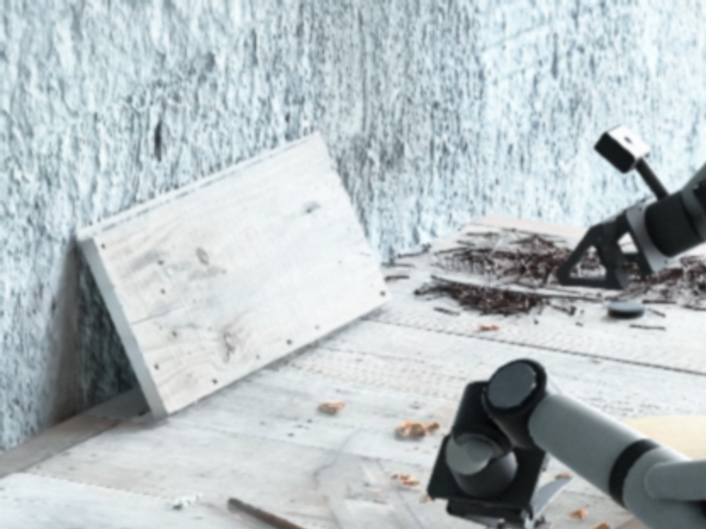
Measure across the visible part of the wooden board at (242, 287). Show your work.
Real span ≈ 19.4 cm
Endpoints: (199, 190), (275, 360)
Span in pixels = √((275 − 199)² + (360 − 190)²) = 186 px
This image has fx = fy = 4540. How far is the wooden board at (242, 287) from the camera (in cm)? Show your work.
Depth = focal length × real span ÷ span in pixels = 4540 × 19.4 ÷ 186 = 473.5 cm
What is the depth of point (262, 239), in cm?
476.7
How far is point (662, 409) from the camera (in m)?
4.625
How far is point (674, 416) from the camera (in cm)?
456.9
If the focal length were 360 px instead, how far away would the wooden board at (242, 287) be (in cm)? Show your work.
Depth = focal length × real span ÷ span in pixels = 360 × 19.4 ÷ 186 = 37.5 cm
